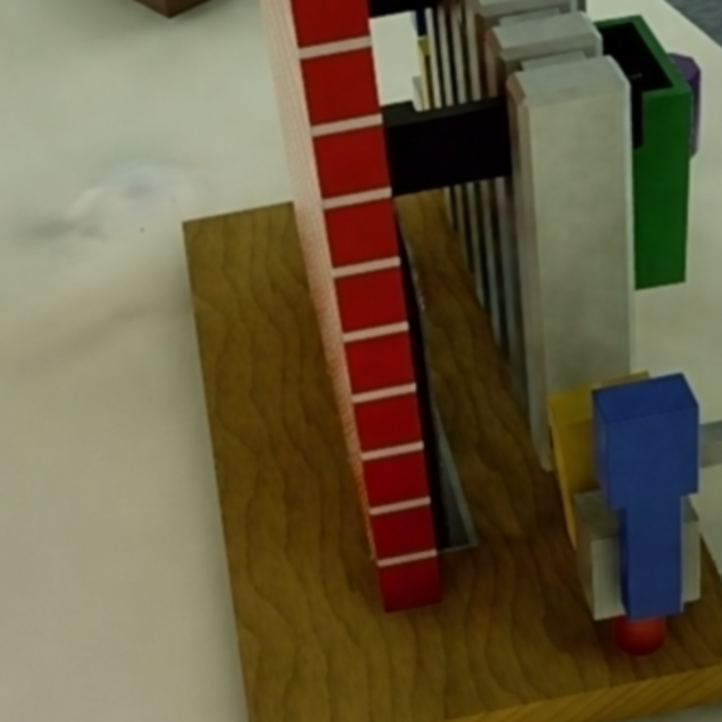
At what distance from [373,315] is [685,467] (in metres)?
0.071

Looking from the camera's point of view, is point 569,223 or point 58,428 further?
point 58,428

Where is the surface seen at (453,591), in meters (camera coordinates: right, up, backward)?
(0.022, -0.056, -0.411)

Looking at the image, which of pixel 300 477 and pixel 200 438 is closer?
pixel 300 477

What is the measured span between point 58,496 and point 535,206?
181mm

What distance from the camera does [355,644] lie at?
0.402 metres

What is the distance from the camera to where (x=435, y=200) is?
54.3 cm

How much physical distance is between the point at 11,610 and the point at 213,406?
3.12 inches

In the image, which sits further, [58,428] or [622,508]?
[58,428]

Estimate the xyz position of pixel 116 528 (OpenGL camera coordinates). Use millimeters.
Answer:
(-67, -46, -463)

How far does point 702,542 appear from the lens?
41.5 cm

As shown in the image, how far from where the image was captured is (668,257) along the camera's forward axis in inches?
16.78

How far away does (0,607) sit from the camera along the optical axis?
44.5cm

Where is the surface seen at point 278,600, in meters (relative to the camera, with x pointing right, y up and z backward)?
(-0.020, -0.058, -0.416)

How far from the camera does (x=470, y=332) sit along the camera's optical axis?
48.8 cm

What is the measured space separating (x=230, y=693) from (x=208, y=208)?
0.214 m

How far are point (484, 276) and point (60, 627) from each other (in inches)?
5.67

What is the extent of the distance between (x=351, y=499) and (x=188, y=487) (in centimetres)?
5.6

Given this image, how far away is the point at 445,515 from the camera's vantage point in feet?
1.379

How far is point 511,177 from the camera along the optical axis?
1.255 ft

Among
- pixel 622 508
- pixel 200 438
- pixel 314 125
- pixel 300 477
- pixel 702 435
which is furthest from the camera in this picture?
pixel 200 438

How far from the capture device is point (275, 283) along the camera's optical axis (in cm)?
51.7

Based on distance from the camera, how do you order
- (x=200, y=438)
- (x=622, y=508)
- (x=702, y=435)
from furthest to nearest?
(x=200, y=438)
(x=702, y=435)
(x=622, y=508)
